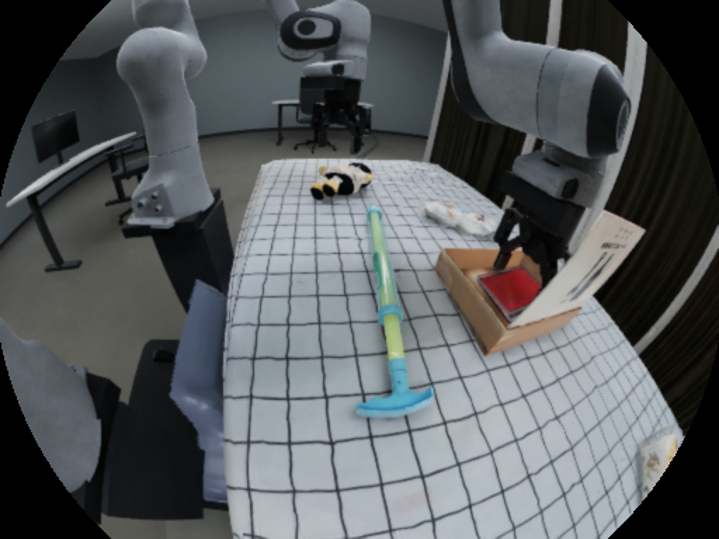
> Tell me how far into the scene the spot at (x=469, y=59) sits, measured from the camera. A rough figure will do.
~16 centimetres
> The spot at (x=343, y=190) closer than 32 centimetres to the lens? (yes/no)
No
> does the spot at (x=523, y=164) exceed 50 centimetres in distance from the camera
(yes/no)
No
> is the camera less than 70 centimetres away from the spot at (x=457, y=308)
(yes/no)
Yes
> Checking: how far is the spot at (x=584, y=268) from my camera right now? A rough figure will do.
~19 centimetres
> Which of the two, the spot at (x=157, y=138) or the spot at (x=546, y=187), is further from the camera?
The spot at (x=157, y=138)
